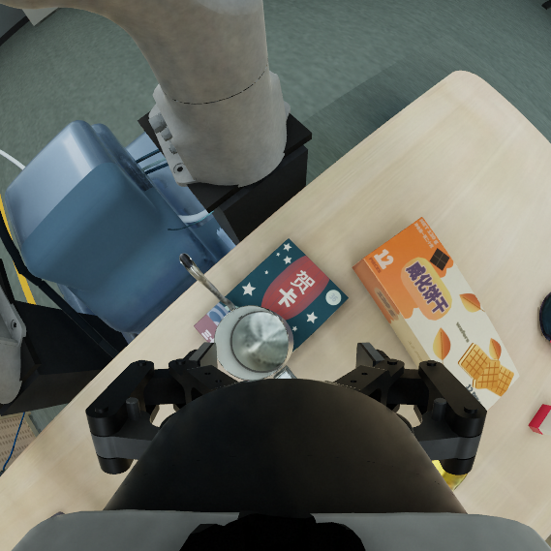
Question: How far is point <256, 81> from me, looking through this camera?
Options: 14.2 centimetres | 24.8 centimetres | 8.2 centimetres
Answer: 24.8 centimetres

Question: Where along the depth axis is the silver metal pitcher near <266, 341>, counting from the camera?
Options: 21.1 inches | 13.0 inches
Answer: 13.0 inches

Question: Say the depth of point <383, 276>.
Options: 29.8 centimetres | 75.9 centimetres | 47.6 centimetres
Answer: 29.8 centimetres

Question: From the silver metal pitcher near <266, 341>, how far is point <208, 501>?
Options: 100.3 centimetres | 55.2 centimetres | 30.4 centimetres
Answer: 30.4 centimetres

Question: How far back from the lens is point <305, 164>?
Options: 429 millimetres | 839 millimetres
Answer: 429 millimetres

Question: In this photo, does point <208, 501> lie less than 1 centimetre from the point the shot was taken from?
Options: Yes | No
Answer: No

